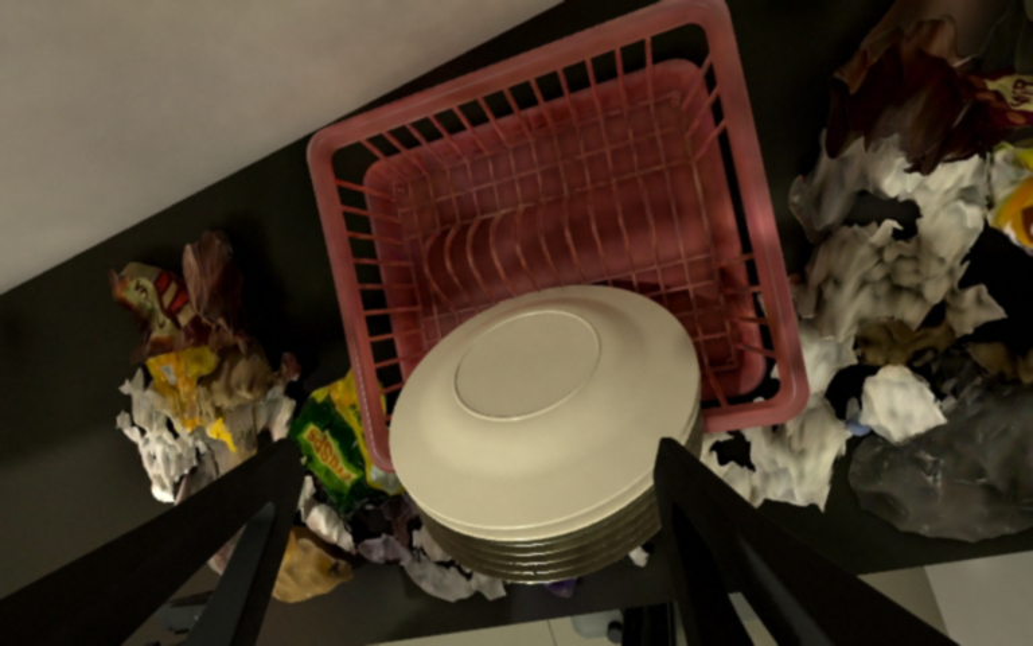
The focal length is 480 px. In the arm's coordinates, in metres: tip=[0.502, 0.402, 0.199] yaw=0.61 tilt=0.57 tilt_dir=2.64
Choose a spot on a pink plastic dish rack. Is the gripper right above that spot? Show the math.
Pink plastic dish rack: pixel (764, 252)
Where the gripper would land: (592, 352)
Error right in the image ≈ 0.116 m
Error up in the image ≈ 0.072 m
Image right, in the arm's axes = (cos(yaw), sin(yaw)) = (cos(0.61), sin(0.61)) = (0.820, 0.573)
Image up, in the arm's axes = (-sin(yaw), cos(yaw)) = (-0.573, 0.820)
Move = error right · image right + error up · image up = 0.116 · (0.820, 0.573) + 0.072 · (-0.573, 0.820) = (0.054, 0.126) m
Target = tip + move = (0.502, 0.402) + (0.054, 0.126) = (0.556, 0.528) m
Distance to move = √(0.054² + 0.126²) = 0.137 m
Lined up (within 0.02 m)? 0.137 ≥ 0.02, so no
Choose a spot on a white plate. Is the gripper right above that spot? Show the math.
White plate: pixel (546, 429)
Where the gripper would land: (592, 352)
Error right in the image ≈ -0.023 m
Error up in the image ≈ -0.045 m
Image right, in the arm's axes = (cos(yaw), sin(yaw)) = (cos(0.61), sin(0.61)) = (0.820, 0.573)
Image up, in the arm's axes = (-sin(yaw), cos(yaw)) = (-0.573, 0.820)
Move = error right · image right + error up · image up = -0.023 · (0.820, 0.573) + (-0.045) · (-0.573, 0.820) = (0.007, -0.050) m
Target = tip + move = (0.502, 0.402) + (0.007, -0.050) = (0.509, 0.352) m
Distance to move = √(0.007² + (-0.050)²) = 0.050 m
Lined up (within 0.02 m)? 0.050 ≥ 0.02, so no
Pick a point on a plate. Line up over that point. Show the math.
Plate: pixel (499, 576)
Where the gripper would land: (592, 352)
Error right in the image ≈ -0.051 m
Error up in the image ≈ -0.139 m
Image right, in the arm's axes = (cos(yaw), sin(yaw)) = (cos(0.61), sin(0.61)) = (0.820, 0.573)
Image up, in the arm's axes = (-sin(yaw), cos(yaw)) = (-0.573, 0.820)
Move = error right · image right + error up · image up = -0.051 · (0.820, 0.573) + (-0.139) · (-0.573, 0.820) = (0.038, -0.143) m
Target = tip + move = (0.502, 0.402) + (0.038, -0.143) = (0.540, 0.259) m
Distance to move = √(0.038² + (-0.143)²) = 0.148 m
Lined up before the move (within 0.02 m)? 0.148 ≥ 0.02, so no
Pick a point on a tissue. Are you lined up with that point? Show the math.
Tissue: pixel (930, 279)
Where the gripper would land: (592, 352)
Error right in the image ≈ 0.256 m
Error up in the image ≈ 0.055 m
Image right, in the arm's axes = (cos(yaw), sin(yaw)) = (cos(0.61), sin(0.61)) = (0.820, 0.573)
Image up, in the arm's axes = (-sin(yaw), cos(yaw)) = (-0.573, 0.820)
Move = error right · image right + error up · image up = 0.256 · (0.820, 0.573) + 0.055 · (-0.573, 0.820) = (0.178, 0.192) m
Target = tip + move = (0.502, 0.402) + (0.178, 0.192) = (0.680, 0.594) m
Distance to move = √(0.178² + 0.192²) = 0.262 m
Lined up (within 0.02 m)? 0.262 ≥ 0.02, so no
